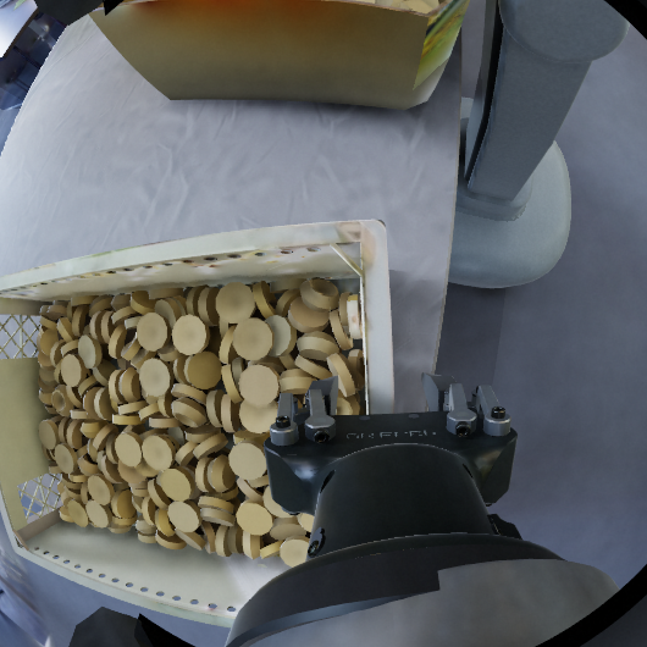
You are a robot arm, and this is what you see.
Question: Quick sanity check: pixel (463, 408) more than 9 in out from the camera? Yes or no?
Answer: No

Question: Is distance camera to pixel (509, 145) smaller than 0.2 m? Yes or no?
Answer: No

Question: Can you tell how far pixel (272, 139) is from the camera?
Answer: About 375 mm from the camera.

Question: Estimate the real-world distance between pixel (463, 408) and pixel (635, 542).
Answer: My estimate is 1796 mm.

